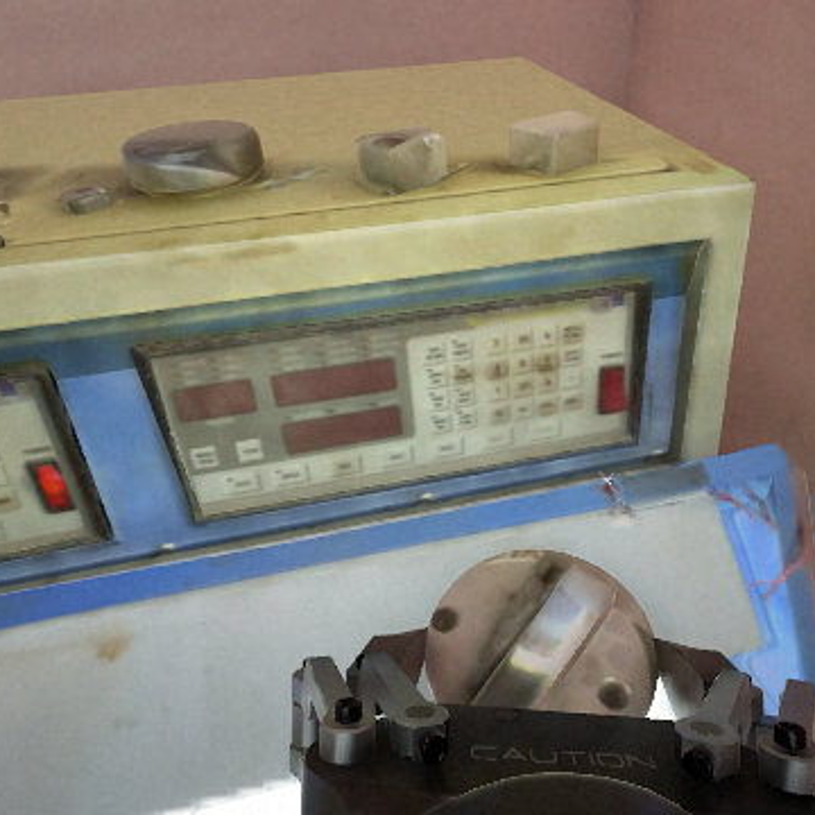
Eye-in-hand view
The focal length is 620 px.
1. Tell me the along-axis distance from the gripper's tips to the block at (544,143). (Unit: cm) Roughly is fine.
8 cm.
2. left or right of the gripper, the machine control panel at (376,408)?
Left.
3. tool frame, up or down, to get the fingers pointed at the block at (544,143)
Up.
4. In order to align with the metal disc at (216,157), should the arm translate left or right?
Left.
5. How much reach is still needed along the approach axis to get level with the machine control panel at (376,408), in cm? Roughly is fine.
9 cm.
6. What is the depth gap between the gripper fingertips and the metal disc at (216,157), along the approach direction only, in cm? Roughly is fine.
6 cm.
